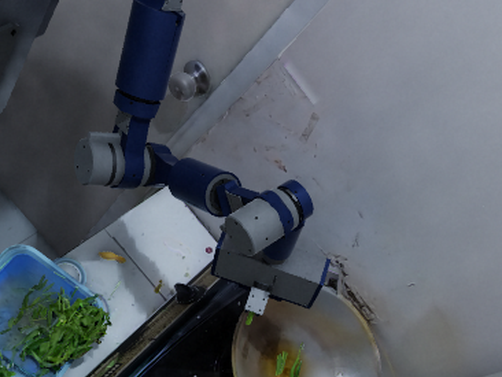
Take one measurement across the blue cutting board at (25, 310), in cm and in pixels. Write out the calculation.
Physical size ≈ 16.2 cm
Edge pixels: (0, 352), (50, 271)
Size in the image = sqrt((50 - 0)^2 + (352 - 271)^2) = 95 px
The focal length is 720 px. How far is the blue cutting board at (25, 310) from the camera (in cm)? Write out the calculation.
Distance from the camera = focal length * physical size / size in the image = 720 * 16.2 / 95 = 122.8 cm
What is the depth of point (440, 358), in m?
1.28
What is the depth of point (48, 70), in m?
1.58
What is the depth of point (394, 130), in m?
1.05
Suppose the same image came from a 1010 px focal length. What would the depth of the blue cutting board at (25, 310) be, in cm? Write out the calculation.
Distance from the camera = focal length * physical size / size in the image = 1010 * 16.2 / 95 = 172.2 cm
